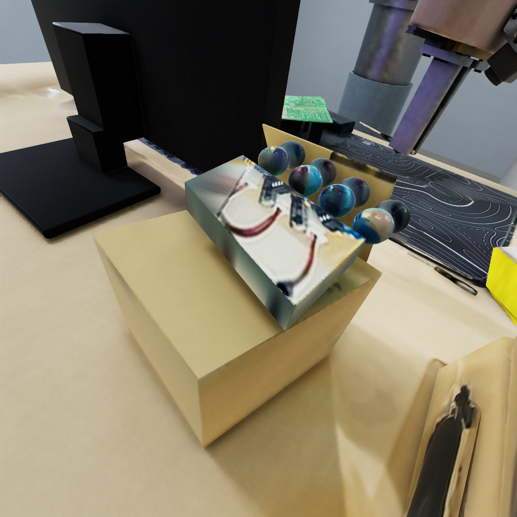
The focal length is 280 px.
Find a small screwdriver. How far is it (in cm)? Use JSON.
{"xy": [465, 287], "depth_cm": 30.8}
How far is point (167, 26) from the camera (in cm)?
26.7
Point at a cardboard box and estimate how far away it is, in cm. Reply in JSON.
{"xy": [303, 264], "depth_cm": 10.9}
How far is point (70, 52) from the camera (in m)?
0.298
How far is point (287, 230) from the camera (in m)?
0.124
